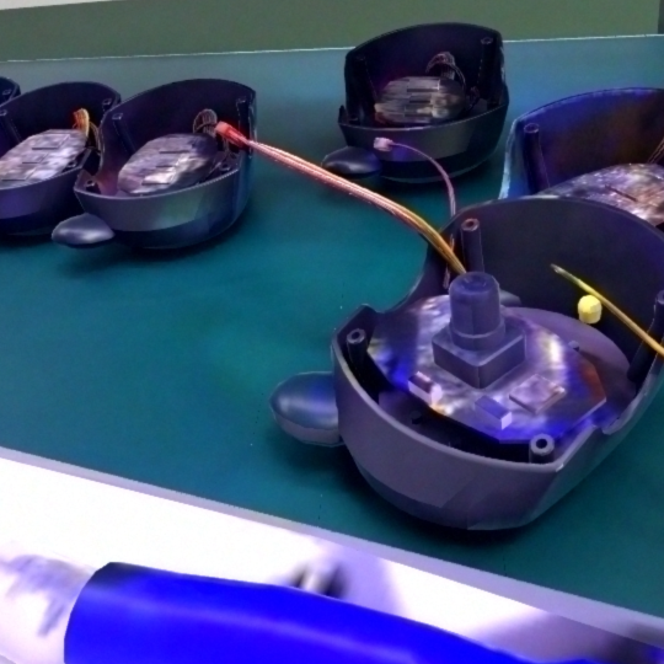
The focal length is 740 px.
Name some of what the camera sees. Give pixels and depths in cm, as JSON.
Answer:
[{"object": "circuit board", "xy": [454, 358], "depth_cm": 18.1}, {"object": "dark housing", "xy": [599, 283], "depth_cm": 20.9}]

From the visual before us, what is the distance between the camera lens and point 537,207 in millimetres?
212

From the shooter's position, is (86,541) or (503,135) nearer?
(86,541)

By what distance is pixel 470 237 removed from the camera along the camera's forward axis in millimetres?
216

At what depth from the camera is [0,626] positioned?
0.15 m

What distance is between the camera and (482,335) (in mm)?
176

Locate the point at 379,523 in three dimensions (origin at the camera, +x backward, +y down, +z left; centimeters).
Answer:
(-19.2, 5.0, -1.2)

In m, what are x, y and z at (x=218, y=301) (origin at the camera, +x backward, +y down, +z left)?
(-0.292, -0.012, 0.045)

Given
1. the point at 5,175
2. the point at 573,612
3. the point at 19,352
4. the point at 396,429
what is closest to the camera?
the point at 573,612

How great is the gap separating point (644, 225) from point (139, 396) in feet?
0.55

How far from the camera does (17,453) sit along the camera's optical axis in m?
0.23

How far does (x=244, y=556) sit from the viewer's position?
17.8 cm

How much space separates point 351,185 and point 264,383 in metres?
0.07

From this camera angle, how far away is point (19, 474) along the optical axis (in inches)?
8.51

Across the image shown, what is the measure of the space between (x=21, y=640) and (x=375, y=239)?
0.21m

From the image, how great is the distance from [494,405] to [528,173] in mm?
134

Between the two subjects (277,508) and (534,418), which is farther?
(277,508)

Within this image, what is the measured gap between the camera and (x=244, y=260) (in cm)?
31.5
